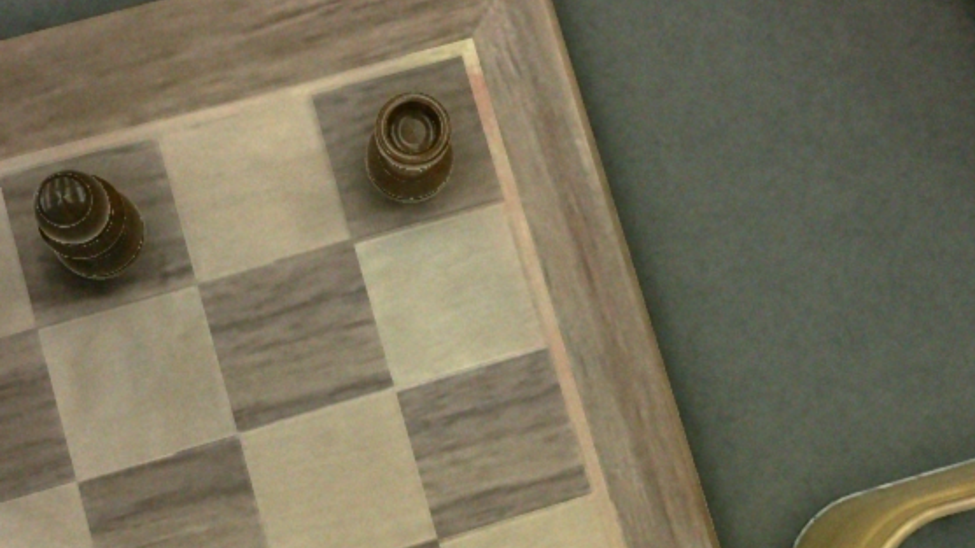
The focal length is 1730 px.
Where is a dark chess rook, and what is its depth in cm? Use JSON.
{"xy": [410, 174], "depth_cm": 32.6}
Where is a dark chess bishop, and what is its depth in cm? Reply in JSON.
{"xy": [114, 231], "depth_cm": 30.6}
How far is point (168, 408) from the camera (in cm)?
32.6
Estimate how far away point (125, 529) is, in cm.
32.2
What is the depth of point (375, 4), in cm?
34.3
